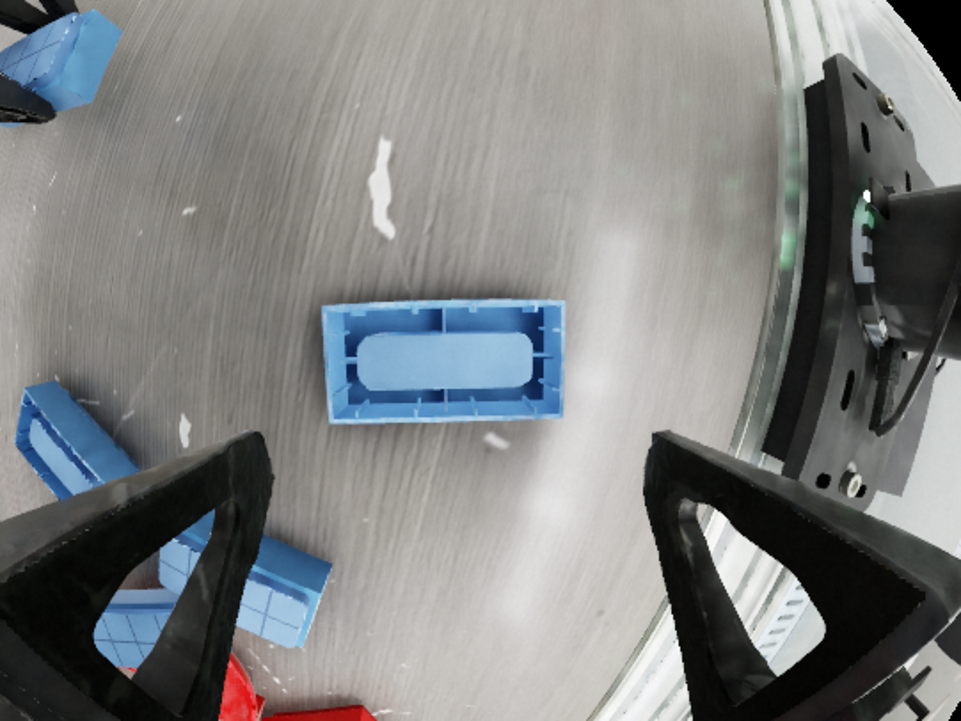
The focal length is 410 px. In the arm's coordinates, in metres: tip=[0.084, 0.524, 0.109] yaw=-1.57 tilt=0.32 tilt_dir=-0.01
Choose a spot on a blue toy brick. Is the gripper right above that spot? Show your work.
Blue toy brick: at (503, 364)
Where the gripper would land: (453, 413)
Error right in the image ≈ 0.012 m
Error up in the image ≈ 0.018 m
Image right, in the arm's axes = (cos(yaw), sin(yaw)) = (cos(-1.57), sin(-1.57)) = (0.001, -1.000)
Image up, in the arm's axes = (-sin(yaw), cos(yaw)) = (1.000, 0.001)
Move = error right * image right + error up * image up = 0.012 * (0.001, -1.000) + 0.018 * (1.000, 0.001) = (0.018, -0.012) m
New position = tip + move = (0.084, 0.524) + (0.018, -0.012) = (0.102, 0.512) m
Distance to move = sqrt(0.018^2 + (-0.012)^2) = 0.022 m
Lined up (within 0.02 m)? 0.022 >= 0.02, so no
